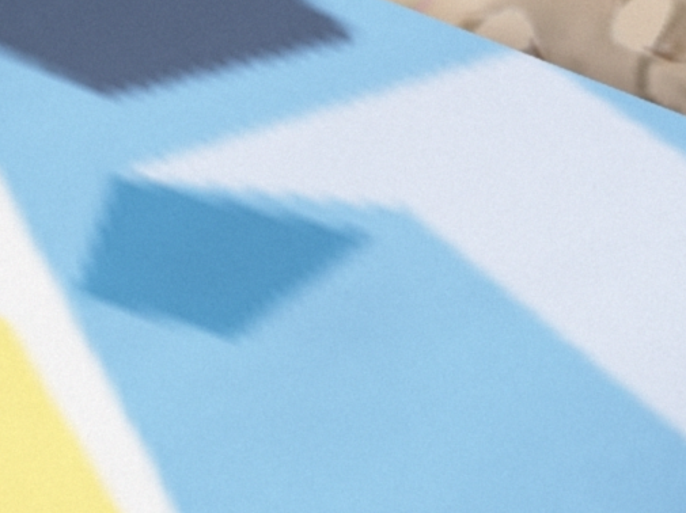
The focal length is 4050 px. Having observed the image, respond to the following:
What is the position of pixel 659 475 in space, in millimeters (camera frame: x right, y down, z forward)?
(101, 70, 1294)

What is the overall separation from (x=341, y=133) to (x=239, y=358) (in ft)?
0.269

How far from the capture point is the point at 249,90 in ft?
4.343

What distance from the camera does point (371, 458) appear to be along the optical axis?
1295 mm

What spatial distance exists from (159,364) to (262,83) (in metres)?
0.099

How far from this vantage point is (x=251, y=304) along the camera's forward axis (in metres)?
1.307

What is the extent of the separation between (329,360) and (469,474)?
0.058 metres

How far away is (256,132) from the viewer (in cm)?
132.1

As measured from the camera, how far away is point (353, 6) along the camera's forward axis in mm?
1330

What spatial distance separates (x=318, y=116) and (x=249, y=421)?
104mm

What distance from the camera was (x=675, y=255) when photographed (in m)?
1.311

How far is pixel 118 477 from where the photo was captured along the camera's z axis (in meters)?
1.294

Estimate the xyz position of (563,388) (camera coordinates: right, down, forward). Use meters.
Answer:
(0.071, 0.043, 1.301)

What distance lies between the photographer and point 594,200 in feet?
4.315

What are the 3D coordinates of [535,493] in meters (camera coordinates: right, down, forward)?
(0.062, 0.076, 1.293)

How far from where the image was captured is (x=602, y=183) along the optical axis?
1316 mm

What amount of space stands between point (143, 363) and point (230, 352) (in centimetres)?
2.8

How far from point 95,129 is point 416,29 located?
0.110 metres
